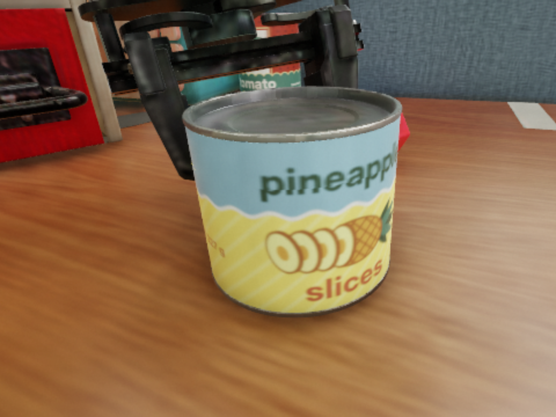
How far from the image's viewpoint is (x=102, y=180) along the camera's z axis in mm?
225

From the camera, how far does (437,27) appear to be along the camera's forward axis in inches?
13.76

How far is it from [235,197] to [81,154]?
214 mm

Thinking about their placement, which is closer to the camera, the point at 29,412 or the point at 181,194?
the point at 29,412

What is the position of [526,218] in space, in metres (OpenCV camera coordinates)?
(0.108, 0.004, 0.154)

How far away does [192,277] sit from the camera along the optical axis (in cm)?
13.5

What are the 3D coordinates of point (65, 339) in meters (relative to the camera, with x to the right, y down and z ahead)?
(-0.060, 0.038, 0.114)

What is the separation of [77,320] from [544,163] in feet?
0.79

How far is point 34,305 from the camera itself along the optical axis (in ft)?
0.42

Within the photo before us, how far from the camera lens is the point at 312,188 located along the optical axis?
0.09 metres

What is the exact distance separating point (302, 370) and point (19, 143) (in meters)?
0.25

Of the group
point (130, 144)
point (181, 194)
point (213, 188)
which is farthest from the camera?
point (130, 144)

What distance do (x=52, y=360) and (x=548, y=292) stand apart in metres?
0.15

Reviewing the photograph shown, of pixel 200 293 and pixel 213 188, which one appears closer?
pixel 213 188

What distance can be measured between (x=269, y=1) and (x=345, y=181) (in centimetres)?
8.5

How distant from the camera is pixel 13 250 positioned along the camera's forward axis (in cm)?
16.1

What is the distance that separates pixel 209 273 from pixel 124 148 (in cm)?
17.7

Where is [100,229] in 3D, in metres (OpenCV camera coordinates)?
(-0.077, 0.009, 0.172)

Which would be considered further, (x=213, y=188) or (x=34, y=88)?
(x=34, y=88)

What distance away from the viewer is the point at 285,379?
0.309 feet

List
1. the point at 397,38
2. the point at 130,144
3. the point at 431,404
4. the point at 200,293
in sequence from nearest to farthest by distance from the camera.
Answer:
the point at 431,404
the point at 200,293
the point at 130,144
the point at 397,38

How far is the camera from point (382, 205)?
10.7 cm

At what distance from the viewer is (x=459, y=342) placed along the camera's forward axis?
0.324 ft
